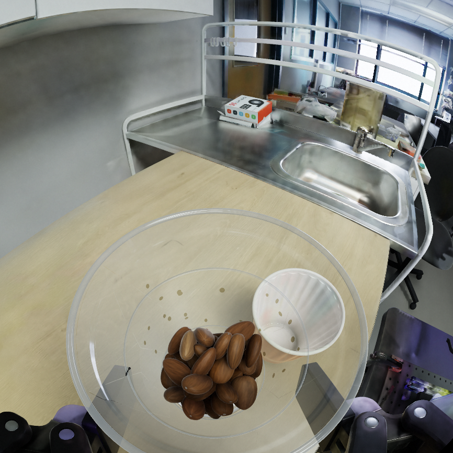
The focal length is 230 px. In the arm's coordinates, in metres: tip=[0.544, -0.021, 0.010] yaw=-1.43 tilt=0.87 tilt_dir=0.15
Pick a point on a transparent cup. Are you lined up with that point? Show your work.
Transparent cup: at (256, 246)
Spot straight below the gripper: (215, 383)
Gap right in the image ≈ 0.019 m
Gap up in the image ≈ 0.052 m
Image right, in the arm's axes = (cos(yaw), sin(yaw)) = (cos(-1.43), sin(-1.43)) = (0.140, -0.990)
Image up, in the arm's axes = (-sin(yaw), cos(yaw)) = (0.990, 0.140)
Move = gap right * image right + gap up * image up = 0.019 * (0.140, -0.990) + 0.052 * (0.990, 0.140) = (0.054, -0.012) m
Target = tip + move = (0.544, -0.021) + (0.054, -0.012) = (0.598, -0.033) m
Distance to move = sqrt(0.054^2 + (-0.012)^2) = 0.055 m
Lined up (within 0.02 m)? 0.055 >= 0.02, so no
